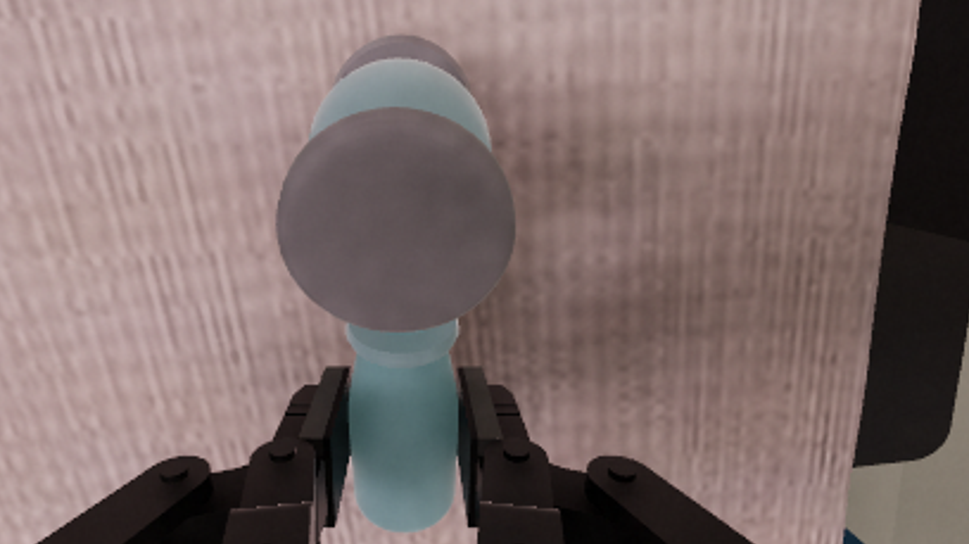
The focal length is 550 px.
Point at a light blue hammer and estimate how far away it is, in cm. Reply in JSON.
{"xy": [400, 198], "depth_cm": 7.2}
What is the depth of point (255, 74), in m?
0.164
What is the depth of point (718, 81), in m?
0.165
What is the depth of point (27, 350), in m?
0.190
